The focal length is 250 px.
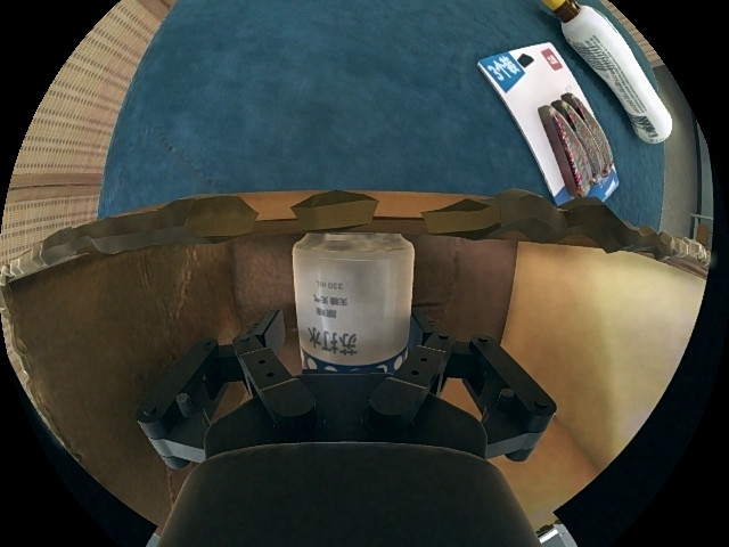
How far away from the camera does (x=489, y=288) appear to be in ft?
0.598

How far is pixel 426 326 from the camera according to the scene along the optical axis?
0.409ft

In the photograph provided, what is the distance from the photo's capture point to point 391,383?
68mm

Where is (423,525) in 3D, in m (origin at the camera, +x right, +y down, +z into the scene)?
(0.006, 0.027, 0.017)

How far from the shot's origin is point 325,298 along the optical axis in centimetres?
11.0

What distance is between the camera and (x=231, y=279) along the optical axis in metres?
0.164

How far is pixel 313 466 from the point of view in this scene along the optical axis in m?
0.025

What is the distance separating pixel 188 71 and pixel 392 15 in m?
0.172

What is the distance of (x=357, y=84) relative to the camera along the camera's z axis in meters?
0.143

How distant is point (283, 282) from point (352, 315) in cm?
8.0

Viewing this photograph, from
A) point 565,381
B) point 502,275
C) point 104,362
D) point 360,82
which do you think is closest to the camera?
point 104,362

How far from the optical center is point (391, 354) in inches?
4.80

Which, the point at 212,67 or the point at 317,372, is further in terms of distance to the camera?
the point at 212,67

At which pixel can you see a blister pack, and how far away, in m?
[545, 128], 0.151 m

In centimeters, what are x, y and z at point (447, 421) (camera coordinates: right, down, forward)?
(2.4, 4.3, 6.2)

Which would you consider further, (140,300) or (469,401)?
(469,401)

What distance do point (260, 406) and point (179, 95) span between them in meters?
0.228

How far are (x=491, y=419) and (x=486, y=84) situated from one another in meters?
0.222
